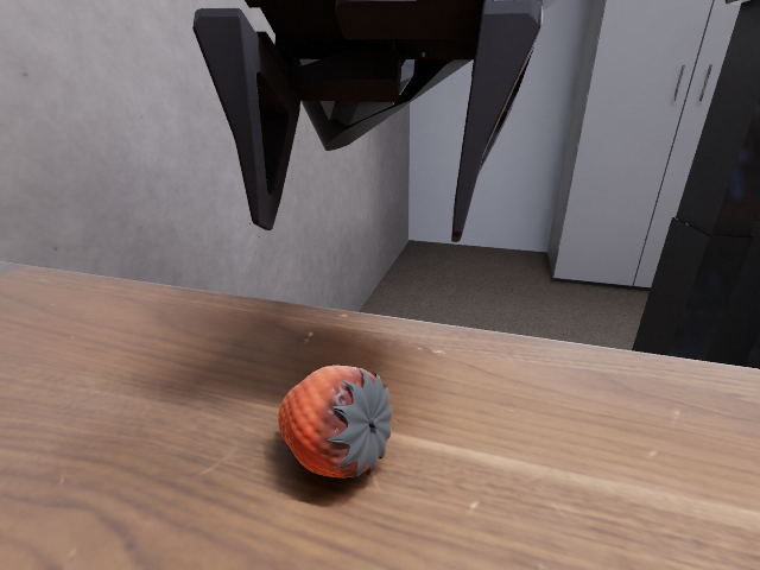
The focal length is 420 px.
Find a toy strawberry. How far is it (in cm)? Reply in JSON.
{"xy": [355, 406], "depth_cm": 16.0}
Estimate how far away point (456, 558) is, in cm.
14.7
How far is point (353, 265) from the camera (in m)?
1.935
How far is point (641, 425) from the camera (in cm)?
20.3
